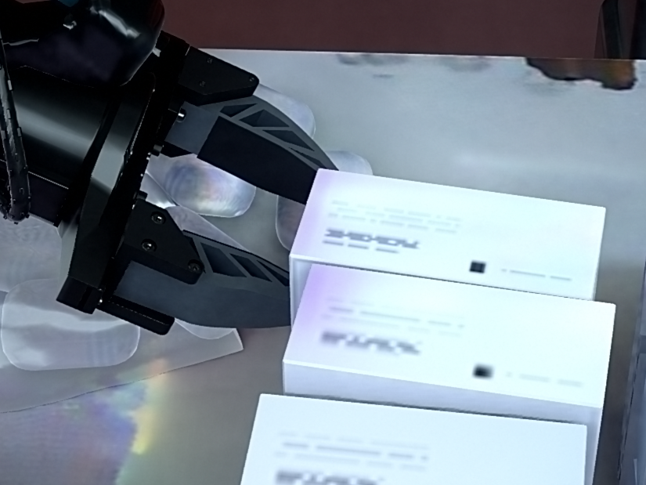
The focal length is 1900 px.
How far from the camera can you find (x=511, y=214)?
2.125 feet

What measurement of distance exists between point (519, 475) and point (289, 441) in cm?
7.0

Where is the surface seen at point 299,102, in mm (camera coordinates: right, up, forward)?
(-12, 69, 940)

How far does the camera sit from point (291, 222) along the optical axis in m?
0.877

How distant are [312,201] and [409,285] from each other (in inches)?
2.06

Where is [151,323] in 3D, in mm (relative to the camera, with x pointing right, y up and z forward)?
(-66, -31, 725)

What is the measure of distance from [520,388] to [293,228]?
0.302m

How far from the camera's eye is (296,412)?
583mm

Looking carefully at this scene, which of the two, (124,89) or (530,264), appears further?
(124,89)

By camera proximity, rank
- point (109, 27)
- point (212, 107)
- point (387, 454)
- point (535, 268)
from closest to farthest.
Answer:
point (387, 454) → point (535, 268) → point (109, 27) → point (212, 107)

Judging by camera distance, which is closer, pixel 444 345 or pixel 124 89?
pixel 444 345

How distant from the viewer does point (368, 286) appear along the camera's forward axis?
0.623m

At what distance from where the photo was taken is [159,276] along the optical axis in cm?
71.1

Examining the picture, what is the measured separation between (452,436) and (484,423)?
1.1 centimetres

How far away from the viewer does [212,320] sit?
728 millimetres

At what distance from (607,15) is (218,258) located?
0.532 meters

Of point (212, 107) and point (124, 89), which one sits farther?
point (212, 107)

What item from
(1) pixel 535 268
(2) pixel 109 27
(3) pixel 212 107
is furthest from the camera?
(3) pixel 212 107

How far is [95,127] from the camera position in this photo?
0.716 meters

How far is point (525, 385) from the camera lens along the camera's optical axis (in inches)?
23.23

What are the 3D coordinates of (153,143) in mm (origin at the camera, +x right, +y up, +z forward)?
(-68, 39, 760)

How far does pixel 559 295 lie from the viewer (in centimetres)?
62.0

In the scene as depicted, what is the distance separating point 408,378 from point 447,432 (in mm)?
25
